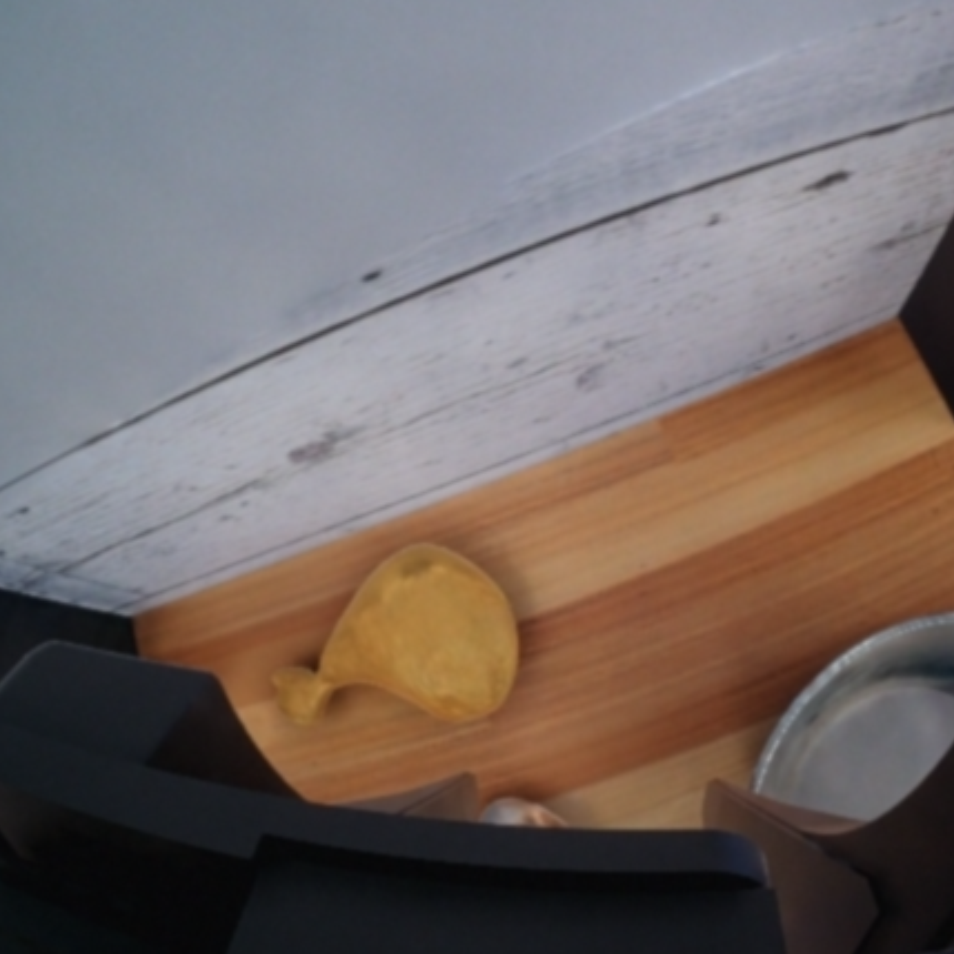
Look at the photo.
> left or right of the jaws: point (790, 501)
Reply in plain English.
My answer: right.
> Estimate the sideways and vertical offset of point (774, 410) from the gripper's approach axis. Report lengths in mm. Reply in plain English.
The in-plane displacement from the gripper axis to point (774, 410) amounts to 61 mm to the right and 45 mm up.
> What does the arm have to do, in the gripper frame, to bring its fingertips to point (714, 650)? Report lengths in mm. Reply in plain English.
It's 38 mm to the right, 17 mm down and 72 mm forward in the gripper's frame.
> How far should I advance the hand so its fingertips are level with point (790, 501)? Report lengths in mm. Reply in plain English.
Looks like 102 mm.
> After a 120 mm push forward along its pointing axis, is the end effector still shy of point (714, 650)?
No.
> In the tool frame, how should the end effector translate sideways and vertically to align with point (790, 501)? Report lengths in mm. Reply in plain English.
Aligning the claw with point (790, 501) in gripper coordinates takes 64 mm to the right and 21 mm up.
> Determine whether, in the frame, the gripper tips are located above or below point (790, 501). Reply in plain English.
The gripper tips appear below point (790, 501) in the frame.
